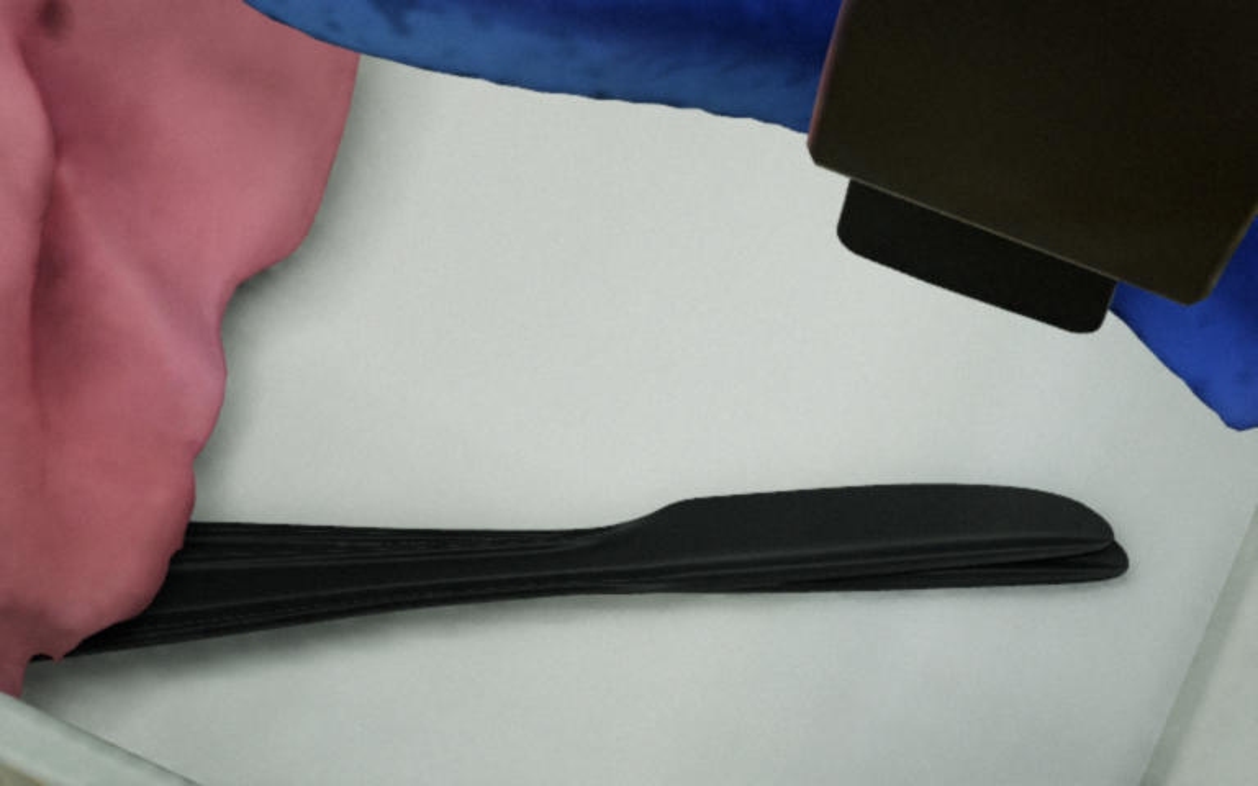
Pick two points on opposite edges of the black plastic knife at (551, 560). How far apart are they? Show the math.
Physical span ~ 13.6 cm
Opposite edges: (152, 600), (1090, 508)
Span in the image = sqrt((1090 - 152)**2 + (600 - 508)**2) = 943 px
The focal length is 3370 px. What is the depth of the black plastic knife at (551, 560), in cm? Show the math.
Distance from the camera = focal length * physical span / span in the image = 3370 * 13.6 / 943 = 48.6 cm
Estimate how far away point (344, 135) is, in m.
0.513
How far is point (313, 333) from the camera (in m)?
0.498
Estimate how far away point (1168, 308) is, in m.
0.265
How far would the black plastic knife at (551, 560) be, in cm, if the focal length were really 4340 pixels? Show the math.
Distance from the camera = focal length * physical span / span in the image = 4340 * 13.6 / 943 = 62.6 cm
